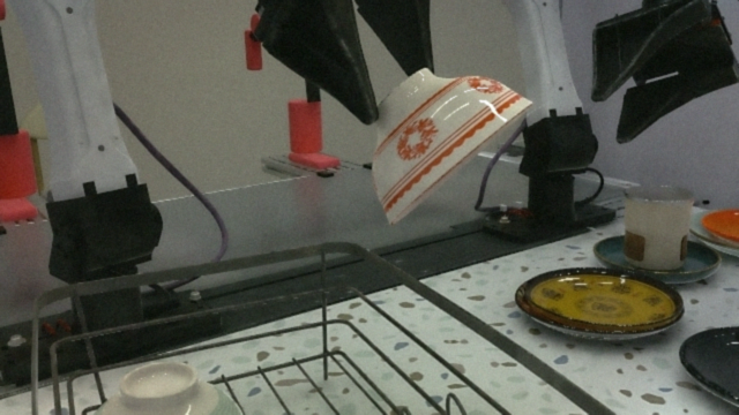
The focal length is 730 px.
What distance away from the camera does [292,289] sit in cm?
81.9

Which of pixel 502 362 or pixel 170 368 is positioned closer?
pixel 170 368

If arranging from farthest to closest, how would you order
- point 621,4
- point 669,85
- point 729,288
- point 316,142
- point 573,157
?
point 316,142
point 621,4
point 573,157
point 729,288
point 669,85

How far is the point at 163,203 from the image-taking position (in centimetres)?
119.7

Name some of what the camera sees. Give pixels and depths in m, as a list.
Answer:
- yellow patterned plate (575,296): 0.753 m
- wire dish rack (453,308): 0.477 m
- white bowl (450,119): 0.403 m

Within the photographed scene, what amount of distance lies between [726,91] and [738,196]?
15.8 centimetres

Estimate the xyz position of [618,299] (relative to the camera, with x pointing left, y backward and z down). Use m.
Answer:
(-0.255, -0.744, 0.094)

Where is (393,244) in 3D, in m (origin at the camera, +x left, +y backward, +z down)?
(-0.031, -0.954, 0.049)

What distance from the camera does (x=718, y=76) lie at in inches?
26.34

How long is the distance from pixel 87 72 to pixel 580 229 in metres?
0.67

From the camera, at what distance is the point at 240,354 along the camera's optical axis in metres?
0.68

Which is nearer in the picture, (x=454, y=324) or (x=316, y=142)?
(x=454, y=324)

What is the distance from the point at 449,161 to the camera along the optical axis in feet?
1.30

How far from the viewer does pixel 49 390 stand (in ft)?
2.04

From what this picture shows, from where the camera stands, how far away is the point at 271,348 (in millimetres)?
685

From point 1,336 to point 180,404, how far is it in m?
0.35

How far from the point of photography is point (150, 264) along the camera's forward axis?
2.979ft

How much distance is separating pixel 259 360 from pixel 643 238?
1.492 feet
